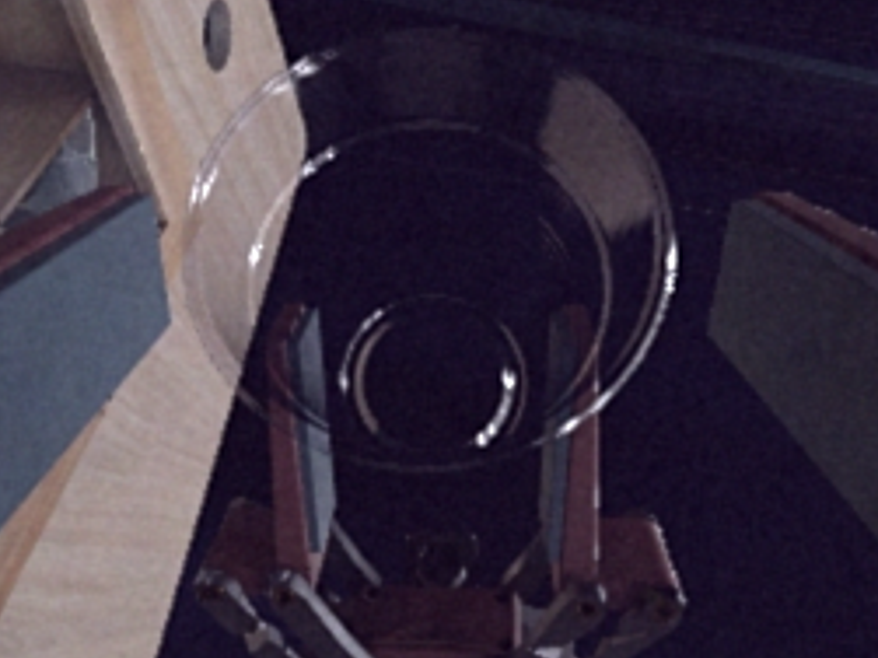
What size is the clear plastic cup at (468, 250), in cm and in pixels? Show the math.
Actual span ≈ 6.8 cm
Opposite edges: (182, 250), (674, 250)
Apparent span = 674 − 182 = 492 px
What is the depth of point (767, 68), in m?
1.67
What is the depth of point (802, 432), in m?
0.07
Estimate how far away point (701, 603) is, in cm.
136.4
